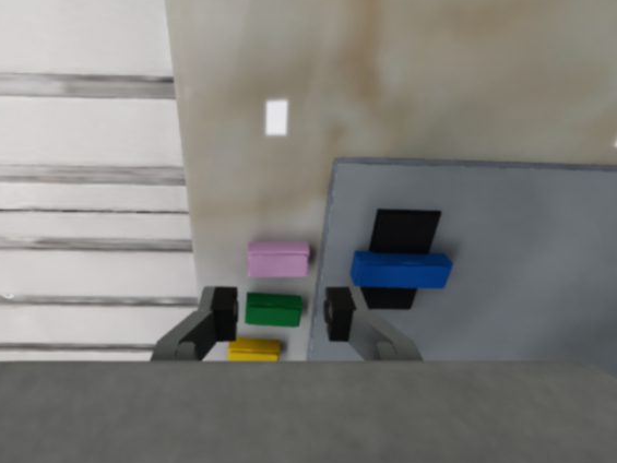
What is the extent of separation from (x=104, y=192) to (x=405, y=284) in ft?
0.524

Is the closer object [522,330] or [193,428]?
[193,428]

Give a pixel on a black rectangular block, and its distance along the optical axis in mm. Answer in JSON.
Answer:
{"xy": [387, 226], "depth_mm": 171}

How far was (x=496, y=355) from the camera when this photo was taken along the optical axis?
234 mm

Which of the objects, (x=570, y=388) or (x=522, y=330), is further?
(x=522, y=330)

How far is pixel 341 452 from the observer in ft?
0.260

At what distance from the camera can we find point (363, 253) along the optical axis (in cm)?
17.6

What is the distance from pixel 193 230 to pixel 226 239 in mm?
18

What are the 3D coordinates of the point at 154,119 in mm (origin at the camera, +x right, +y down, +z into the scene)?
(-69, -50, 136)

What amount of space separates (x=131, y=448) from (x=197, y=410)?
17 millimetres

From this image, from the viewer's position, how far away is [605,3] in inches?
5.48

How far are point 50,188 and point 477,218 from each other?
0.702 ft

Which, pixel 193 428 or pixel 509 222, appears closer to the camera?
pixel 193 428

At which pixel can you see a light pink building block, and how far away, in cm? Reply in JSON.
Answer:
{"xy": [292, 253], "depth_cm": 16.8}

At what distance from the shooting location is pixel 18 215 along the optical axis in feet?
0.489

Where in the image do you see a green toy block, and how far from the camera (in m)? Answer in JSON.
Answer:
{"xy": [259, 312], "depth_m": 0.183}

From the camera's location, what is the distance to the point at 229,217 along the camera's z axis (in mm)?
164

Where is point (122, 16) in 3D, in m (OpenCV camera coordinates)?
(-0.073, -0.084, 0.116)

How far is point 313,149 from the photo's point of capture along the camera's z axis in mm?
152

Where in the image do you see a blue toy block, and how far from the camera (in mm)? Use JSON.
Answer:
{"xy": [388, 268], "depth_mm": 171}

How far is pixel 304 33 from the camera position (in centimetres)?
12.8
